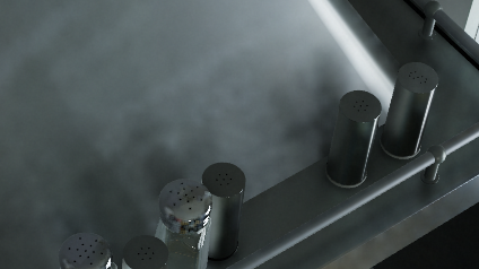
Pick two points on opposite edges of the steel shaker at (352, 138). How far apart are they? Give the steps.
True size ~ 3.0 cm
Edge pixels: (333, 134), (372, 143)
Apparent size = sqrt((372 - 333)**2 + (143 - 134)**2) = 40 px
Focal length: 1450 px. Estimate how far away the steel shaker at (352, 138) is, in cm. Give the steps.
Depth = focal length * true size / apparent size = 1450 * 3.0 / 40 = 108.8 cm
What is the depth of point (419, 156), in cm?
112.2
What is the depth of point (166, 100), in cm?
105.3
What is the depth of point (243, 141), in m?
1.106
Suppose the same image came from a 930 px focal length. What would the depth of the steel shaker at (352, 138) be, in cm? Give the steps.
Depth = focal length * true size / apparent size = 930 * 3.0 / 40 = 69.8 cm
